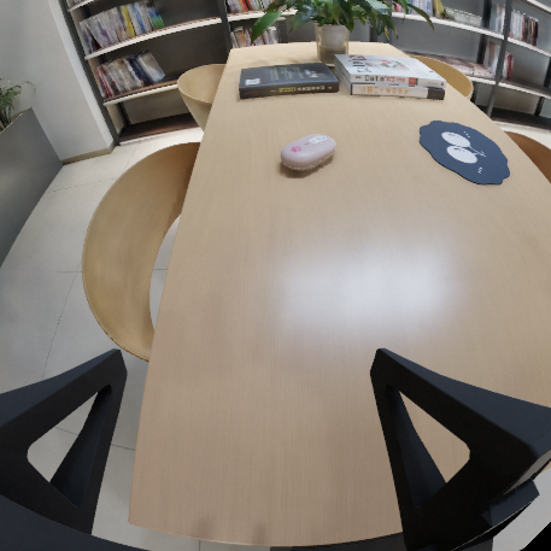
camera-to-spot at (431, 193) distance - 38.2 cm
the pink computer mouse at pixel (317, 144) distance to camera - 41.7 cm
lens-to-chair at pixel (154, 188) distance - 55.1 cm
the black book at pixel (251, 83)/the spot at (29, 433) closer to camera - the spot at (29, 433)
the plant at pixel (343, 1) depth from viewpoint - 48.2 cm
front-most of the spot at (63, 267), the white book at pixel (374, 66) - the white book at pixel (374, 66)
